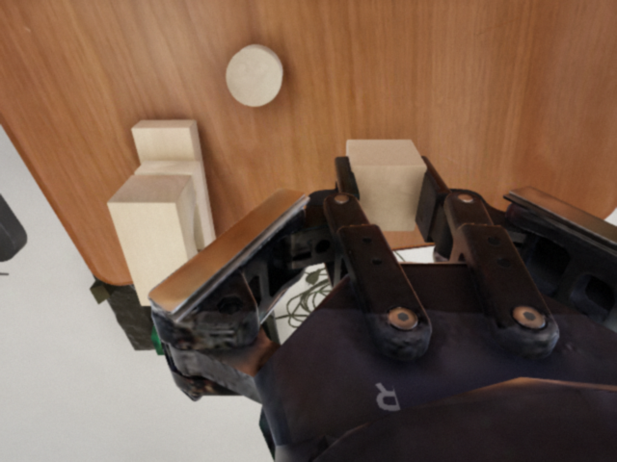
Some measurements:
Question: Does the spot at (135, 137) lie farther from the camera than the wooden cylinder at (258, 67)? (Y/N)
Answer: Y

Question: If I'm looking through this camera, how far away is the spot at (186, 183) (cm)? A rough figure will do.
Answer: 17

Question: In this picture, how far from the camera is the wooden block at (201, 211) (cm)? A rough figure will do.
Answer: 20

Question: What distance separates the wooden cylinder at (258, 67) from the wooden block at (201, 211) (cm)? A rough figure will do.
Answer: 8

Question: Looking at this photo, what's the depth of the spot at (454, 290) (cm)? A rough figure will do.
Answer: 9

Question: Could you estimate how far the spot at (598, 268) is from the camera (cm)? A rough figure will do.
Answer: 10

